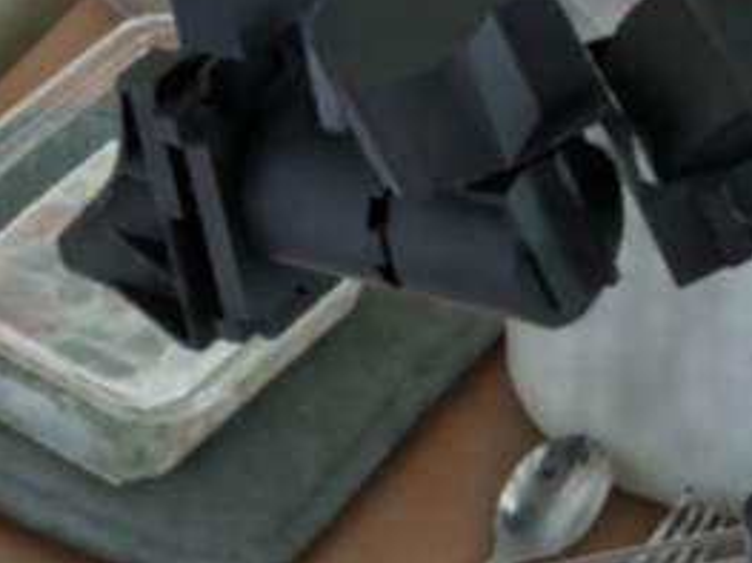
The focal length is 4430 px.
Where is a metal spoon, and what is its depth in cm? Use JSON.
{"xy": [550, 481], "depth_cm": 152.2}
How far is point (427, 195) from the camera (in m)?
1.319
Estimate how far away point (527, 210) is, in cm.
129.3
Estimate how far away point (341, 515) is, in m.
1.518
